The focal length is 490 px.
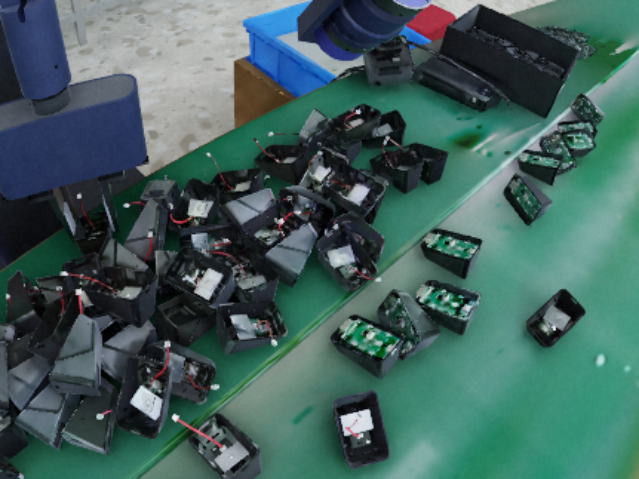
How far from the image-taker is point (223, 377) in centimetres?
44.4

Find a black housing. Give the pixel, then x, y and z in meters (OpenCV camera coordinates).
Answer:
(88, 233), at (-0.272, -0.011, 0.533)

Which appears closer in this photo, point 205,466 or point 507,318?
point 205,466

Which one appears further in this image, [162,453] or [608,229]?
[608,229]

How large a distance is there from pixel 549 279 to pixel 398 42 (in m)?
0.442

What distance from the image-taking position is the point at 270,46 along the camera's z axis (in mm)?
1234

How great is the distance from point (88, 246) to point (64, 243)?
6.1cm

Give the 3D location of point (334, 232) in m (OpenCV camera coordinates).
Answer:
(0.016, -0.008, 0.517)

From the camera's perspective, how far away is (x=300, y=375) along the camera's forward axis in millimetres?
461

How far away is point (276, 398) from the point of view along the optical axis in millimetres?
444

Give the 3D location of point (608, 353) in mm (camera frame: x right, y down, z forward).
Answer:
(347, 133, 503)

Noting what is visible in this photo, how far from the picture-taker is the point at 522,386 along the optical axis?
470 millimetres

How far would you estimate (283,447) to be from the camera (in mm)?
415

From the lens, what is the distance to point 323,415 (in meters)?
0.437

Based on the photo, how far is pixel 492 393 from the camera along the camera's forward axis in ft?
1.519

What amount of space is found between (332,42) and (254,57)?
2.918 ft

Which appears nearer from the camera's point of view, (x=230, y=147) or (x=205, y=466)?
(x=205, y=466)

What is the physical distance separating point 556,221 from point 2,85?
748 millimetres
